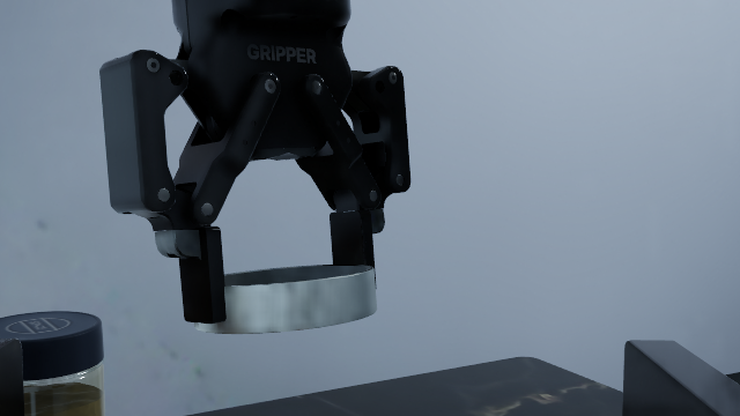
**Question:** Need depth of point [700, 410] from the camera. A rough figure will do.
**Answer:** 4 inches

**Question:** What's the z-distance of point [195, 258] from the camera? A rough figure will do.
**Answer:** 13 inches

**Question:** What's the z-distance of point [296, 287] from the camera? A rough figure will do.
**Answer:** 13 inches

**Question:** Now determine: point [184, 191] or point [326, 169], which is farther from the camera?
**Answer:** point [326, 169]

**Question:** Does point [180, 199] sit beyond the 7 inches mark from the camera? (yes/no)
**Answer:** yes

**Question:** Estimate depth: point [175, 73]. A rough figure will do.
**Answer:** 12 inches

